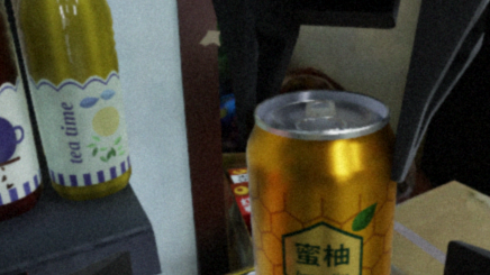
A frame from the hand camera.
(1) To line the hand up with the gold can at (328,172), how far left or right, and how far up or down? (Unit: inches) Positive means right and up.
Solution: [+0.7, +0.5]
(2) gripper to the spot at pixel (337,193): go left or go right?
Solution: right
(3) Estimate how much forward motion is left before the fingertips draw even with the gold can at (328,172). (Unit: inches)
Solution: 1.5
